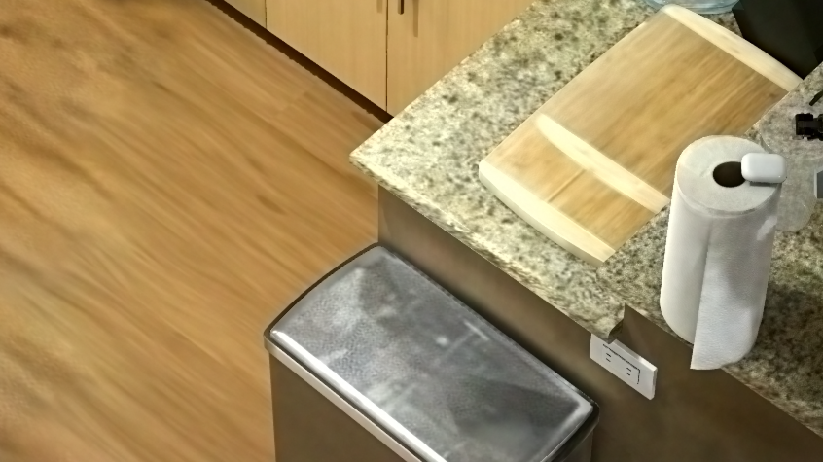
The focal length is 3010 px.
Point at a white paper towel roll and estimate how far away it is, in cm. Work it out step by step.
Location: (703, 247)
Edges: (703, 369), (734, 136)
Span in pixels = sqrt((734 - 703)^2 + (369 - 136)^2) = 235 px
Actual span ≈ 33.0 cm
Distance = focal length * actual span / span in pixels = 3010 * 33.0 / 235 = 422.7 cm
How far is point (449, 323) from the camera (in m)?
4.504
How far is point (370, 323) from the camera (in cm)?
450.1
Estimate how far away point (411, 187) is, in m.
4.421
